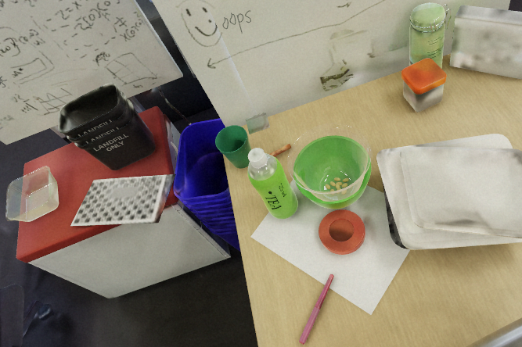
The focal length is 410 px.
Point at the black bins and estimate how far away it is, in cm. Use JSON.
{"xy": [116, 142], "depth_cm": 125.4}
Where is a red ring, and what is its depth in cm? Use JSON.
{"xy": [351, 230], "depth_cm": 80.4}
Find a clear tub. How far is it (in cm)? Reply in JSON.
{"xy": [37, 198], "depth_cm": 140.3}
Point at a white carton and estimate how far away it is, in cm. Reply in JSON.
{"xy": [480, 41], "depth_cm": 85.8}
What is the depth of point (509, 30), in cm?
80.2
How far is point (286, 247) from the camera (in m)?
0.844
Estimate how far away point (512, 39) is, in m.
0.815
